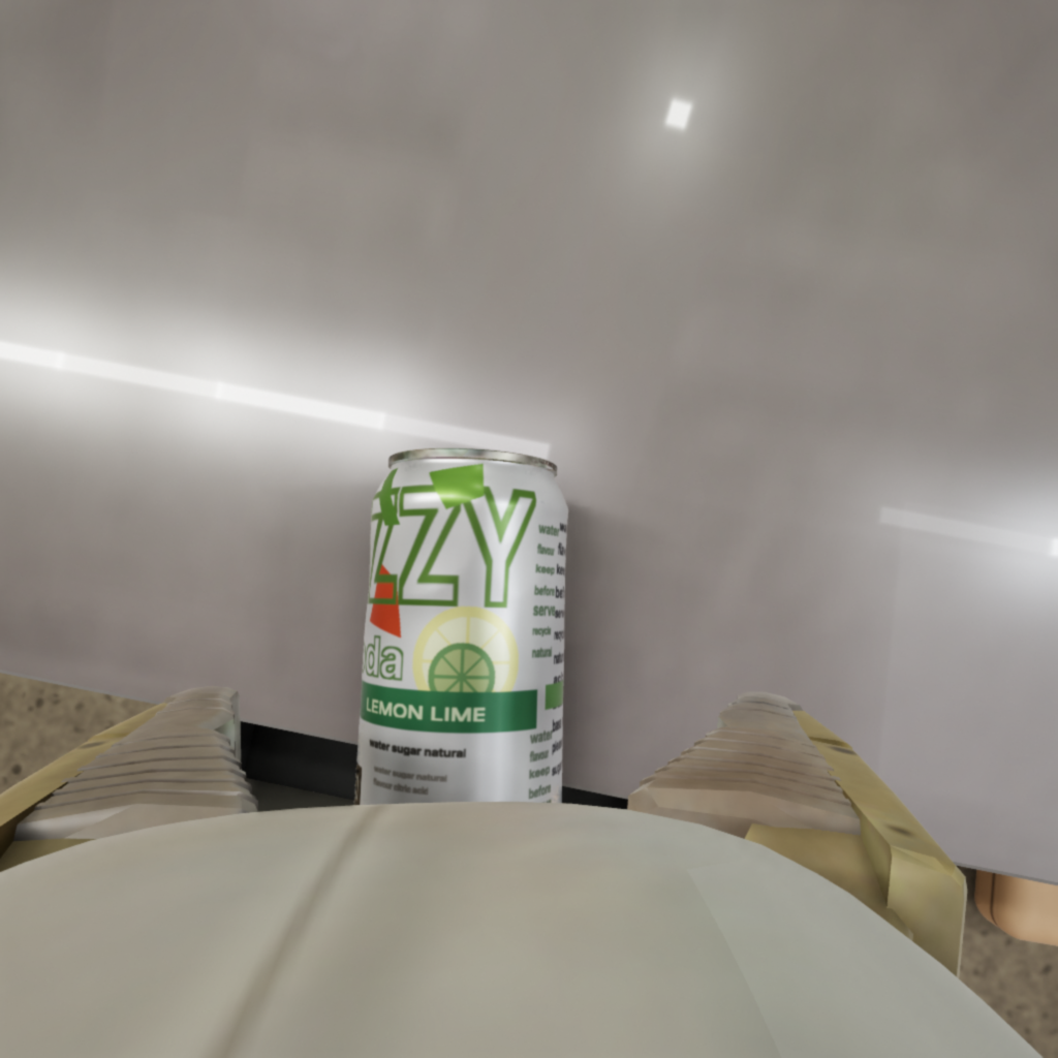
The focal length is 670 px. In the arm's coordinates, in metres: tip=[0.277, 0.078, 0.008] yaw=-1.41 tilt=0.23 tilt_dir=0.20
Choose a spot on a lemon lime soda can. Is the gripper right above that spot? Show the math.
Lemon lime soda can: at (423, 684)
Going straight down, the gripper lands at: (494, 708)
Gap right in the image ~ -0.020 m
Gap up in the image ~ 0.006 m
Image right, in the arm's axes = (cos(yaw), sin(yaw)) = (cos(-1.41), sin(-1.41)) = (0.160, -0.987)
Image up, in the arm's axes = (-sin(yaw), cos(yaw)) = (0.987, 0.160)
Move = gap right * image right + gap up * image up = -0.020 * (0.160, -0.987) + 0.006 * (0.987, 0.160) = (0.003, 0.021) m
Target = tip + move = (0.277, 0.078) + (0.003, 0.021) = (0.280, 0.099) m
Distance to move = sqrt(0.003**2 + 0.021**2) = 0.021 m
Lined up (within 0.02 m)? 0.021 >= 0.02, so no
